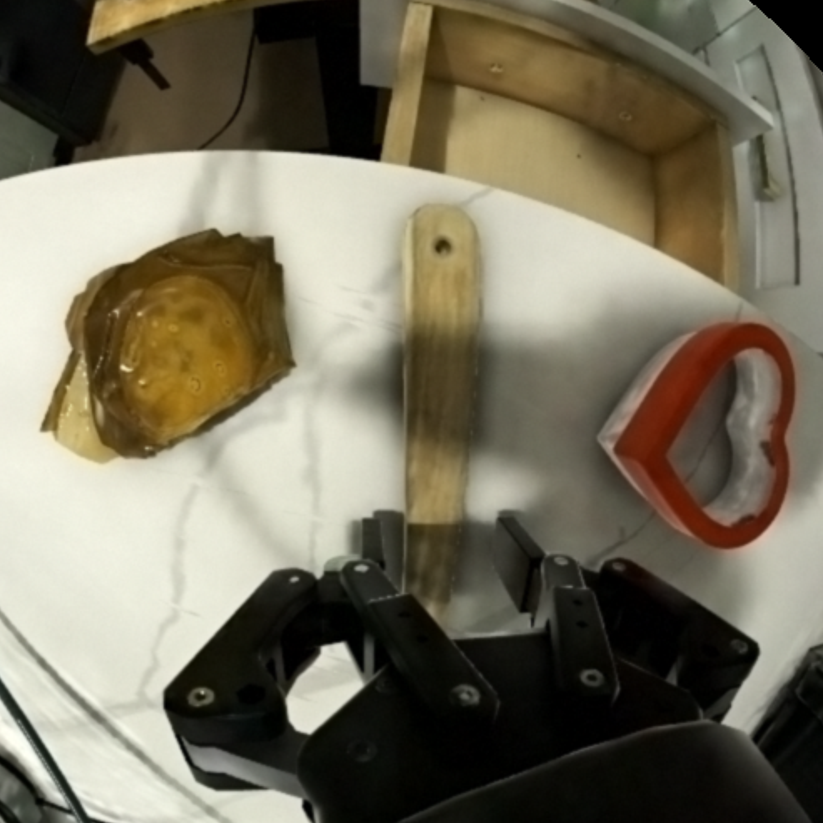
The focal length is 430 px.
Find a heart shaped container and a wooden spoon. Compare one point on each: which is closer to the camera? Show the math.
Heart shaped container: pixel (768, 358), depth ≈ 12.3 cm
Wooden spoon: pixel (428, 555), depth ≈ 17.0 cm
Depths: 12.3 < 17.0
Answer: heart shaped container
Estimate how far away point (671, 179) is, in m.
0.26
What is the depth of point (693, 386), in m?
0.12
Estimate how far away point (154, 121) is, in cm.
84.1
